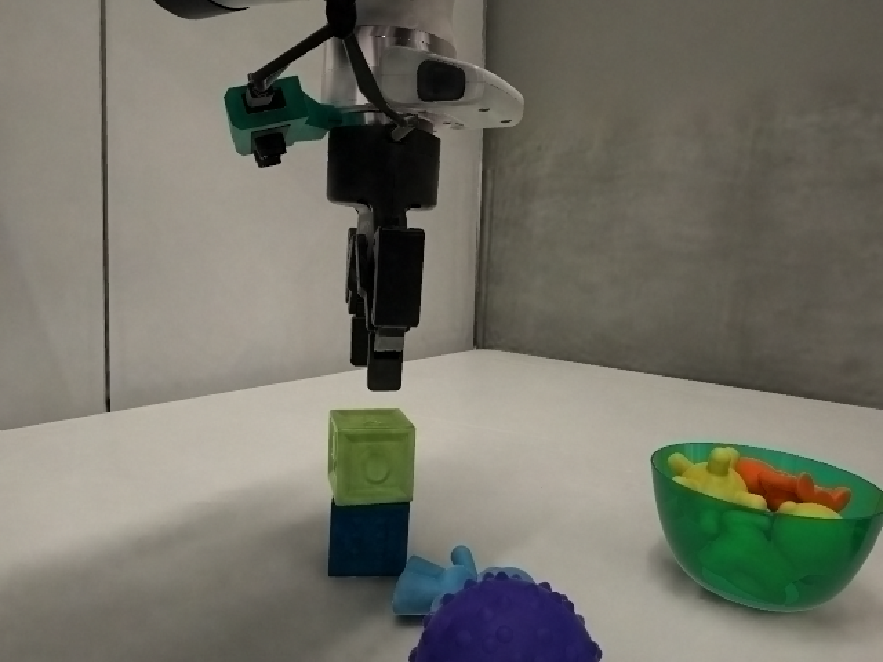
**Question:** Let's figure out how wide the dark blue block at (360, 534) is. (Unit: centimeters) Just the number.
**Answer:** 5.4

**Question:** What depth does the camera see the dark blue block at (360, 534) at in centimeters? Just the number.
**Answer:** 43.5

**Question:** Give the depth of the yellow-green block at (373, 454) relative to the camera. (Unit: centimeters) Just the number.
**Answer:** 42.6

